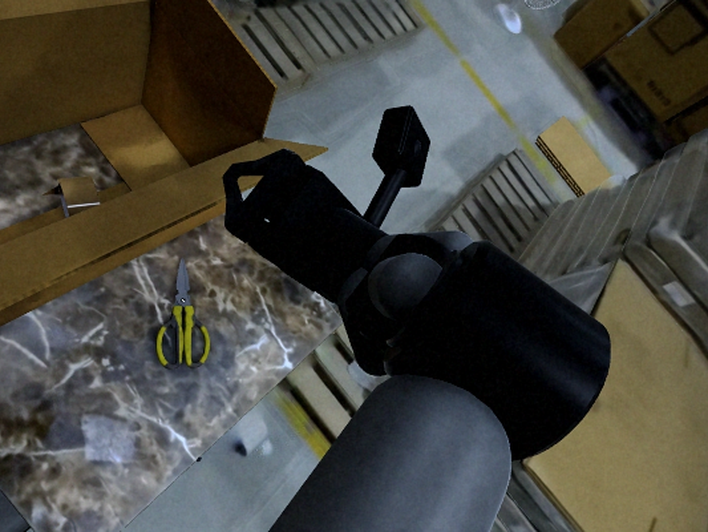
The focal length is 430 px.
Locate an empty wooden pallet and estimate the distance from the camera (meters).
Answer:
[291,77], 2.042 meters

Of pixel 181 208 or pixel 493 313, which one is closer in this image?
pixel 493 313

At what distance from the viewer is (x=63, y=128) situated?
79.8 centimetres

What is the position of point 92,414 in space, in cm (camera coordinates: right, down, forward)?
(-41.0, 23.2, 66.3)

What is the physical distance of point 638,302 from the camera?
1.60 m

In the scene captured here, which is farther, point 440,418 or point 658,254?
point 658,254

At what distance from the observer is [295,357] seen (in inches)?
34.15

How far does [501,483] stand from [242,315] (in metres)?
0.76

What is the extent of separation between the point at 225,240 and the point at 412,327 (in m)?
0.79

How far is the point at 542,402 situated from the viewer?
13.6cm

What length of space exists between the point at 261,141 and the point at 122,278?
1.156ft

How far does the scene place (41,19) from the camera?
58.8cm

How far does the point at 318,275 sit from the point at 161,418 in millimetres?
582

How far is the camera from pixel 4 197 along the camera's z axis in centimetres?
70.8

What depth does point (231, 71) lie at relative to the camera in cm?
64.1

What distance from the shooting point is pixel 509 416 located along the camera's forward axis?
139 mm

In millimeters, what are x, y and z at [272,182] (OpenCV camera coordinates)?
(-52, -53, 275)

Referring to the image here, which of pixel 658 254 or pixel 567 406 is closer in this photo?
pixel 567 406
